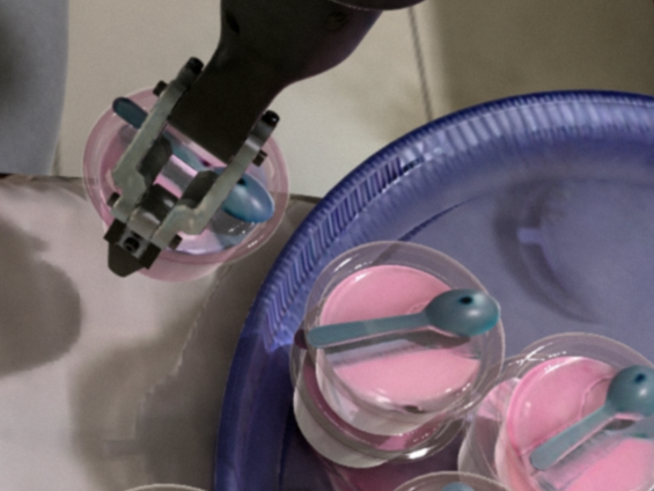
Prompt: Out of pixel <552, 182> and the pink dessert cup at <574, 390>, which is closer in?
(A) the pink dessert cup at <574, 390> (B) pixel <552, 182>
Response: A

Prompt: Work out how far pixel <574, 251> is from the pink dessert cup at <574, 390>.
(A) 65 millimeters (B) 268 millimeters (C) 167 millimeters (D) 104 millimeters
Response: C

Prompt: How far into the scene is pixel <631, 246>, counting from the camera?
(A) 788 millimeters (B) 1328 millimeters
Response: A

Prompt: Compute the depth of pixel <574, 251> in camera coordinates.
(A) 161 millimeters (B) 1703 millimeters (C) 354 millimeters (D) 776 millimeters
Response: D

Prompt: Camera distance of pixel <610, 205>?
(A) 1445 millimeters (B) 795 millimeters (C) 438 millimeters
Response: B

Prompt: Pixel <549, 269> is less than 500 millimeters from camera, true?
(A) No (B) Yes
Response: A

